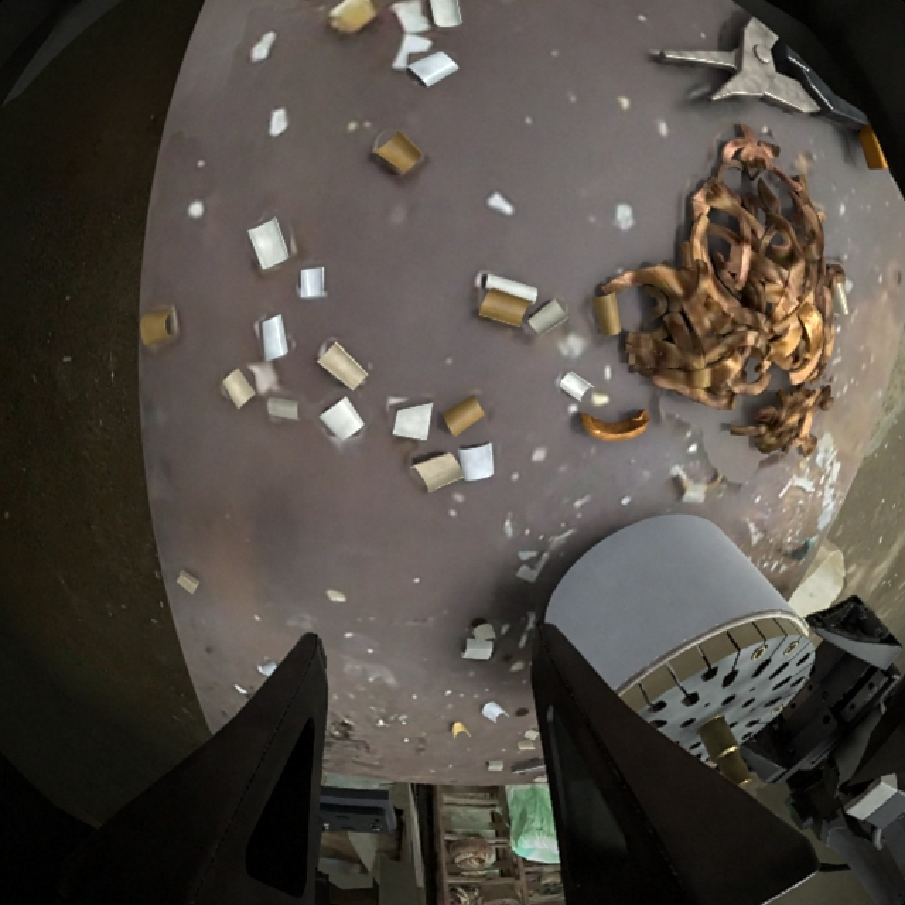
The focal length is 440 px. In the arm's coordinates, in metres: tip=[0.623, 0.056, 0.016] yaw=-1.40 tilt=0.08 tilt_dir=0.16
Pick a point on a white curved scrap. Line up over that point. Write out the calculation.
White curved scrap: at (437, 67)
Spot straight below the gripper: (428, 454)
Gap right in the image ≈ 0.003 m
Gap up in the image ≈ 0.172 m
Image right, in the arm's axes = (cos(yaw), sin(yaw)) = (cos(-1.40), sin(-1.40)) = (0.170, -0.985)
Image up, in the arm's axes = (-sin(yaw), cos(yaw)) = (0.985, 0.170)
Move = gap right × image right + gap up × image up = 0.003 × (0.170, -0.985) + 0.172 × (0.985, 0.170) = (0.170, 0.026) m
New position = tip + move = (0.623, 0.056) + (0.170, 0.026) = (0.793, 0.082) m
Length of the move = √(0.170² + 0.026²) = 0.172 m
Lined up before moving (within 0.02 m)? 0.172 ≥ 0.02, so no
